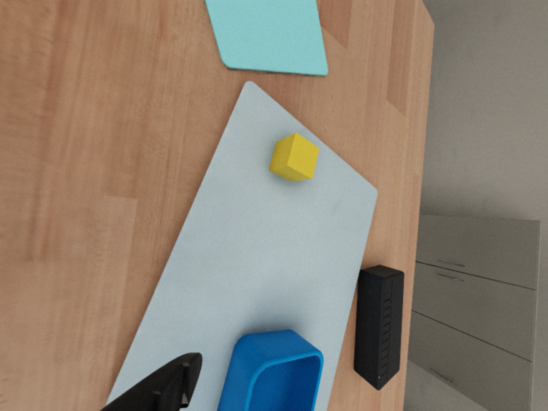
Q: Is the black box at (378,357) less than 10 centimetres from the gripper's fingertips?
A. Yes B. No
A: B
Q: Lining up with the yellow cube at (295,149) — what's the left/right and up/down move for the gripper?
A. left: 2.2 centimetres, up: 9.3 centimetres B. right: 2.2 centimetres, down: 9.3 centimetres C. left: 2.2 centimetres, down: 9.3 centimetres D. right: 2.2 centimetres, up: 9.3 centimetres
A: D
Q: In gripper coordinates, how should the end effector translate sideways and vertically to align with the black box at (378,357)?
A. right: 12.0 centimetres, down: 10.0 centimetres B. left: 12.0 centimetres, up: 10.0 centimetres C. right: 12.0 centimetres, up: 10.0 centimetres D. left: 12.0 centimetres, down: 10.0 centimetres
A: A
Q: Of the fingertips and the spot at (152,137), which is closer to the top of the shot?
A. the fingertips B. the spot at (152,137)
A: B
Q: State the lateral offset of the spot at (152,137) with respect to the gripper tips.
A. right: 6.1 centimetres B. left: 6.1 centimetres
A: B
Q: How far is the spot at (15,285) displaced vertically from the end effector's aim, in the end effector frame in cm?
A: up: 1.8 centimetres
